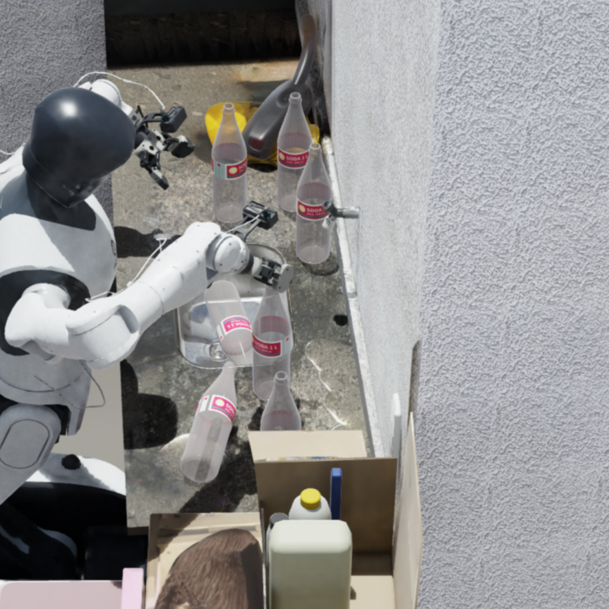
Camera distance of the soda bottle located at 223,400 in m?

About 4.36m.

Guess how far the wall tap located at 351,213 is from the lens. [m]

About 4.52m.

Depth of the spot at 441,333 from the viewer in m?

About 3.72m.

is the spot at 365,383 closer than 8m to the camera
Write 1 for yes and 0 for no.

1

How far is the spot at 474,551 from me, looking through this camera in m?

About 4.13m.

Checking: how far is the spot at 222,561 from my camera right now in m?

About 4.01m.

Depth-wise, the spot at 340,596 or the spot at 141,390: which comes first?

The spot at 340,596.

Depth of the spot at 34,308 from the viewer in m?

About 4.04m.

